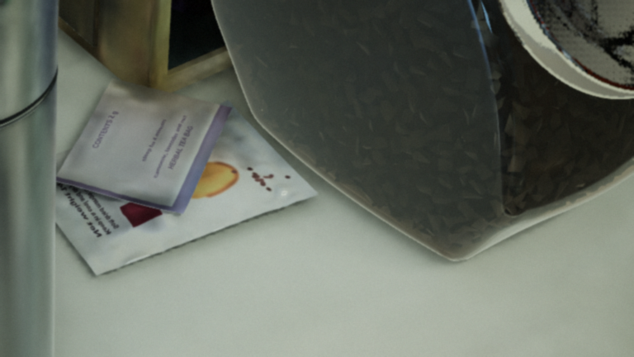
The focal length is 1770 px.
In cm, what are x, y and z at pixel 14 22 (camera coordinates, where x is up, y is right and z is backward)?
(4.6, -8.9, -51.7)

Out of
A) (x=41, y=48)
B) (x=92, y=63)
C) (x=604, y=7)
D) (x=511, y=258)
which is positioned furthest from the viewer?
(x=92, y=63)

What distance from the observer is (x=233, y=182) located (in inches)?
30.34

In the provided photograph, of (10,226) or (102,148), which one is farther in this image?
(102,148)

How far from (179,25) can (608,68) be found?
0.829 ft

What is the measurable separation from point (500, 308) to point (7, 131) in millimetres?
271

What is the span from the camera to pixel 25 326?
1.985 ft

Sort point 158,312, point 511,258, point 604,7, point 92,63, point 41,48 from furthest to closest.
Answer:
point 92,63 → point 511,258 → point 158,312 → point 604,7 → point 41,48

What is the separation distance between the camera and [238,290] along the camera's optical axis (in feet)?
2.403

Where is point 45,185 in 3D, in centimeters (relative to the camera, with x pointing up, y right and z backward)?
(-0.2, -8.9, -57.7)

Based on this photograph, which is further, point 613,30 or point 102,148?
point 102,148

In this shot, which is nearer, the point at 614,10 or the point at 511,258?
the point at 614,10

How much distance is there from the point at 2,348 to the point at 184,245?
0.159 m

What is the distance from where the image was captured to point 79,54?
2.765ft

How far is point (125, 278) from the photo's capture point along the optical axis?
731 millimetres

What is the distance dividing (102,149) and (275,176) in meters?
0.077

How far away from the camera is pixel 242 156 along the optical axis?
78.9 centimetres

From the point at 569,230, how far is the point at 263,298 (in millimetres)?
145

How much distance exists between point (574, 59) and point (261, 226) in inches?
6.77

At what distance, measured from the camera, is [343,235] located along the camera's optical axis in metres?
0.764

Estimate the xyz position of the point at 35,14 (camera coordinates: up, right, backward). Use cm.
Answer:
(4.9, -8.4, -52.4)

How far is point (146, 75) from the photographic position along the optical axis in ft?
2.655

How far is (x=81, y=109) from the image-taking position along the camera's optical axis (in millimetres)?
812
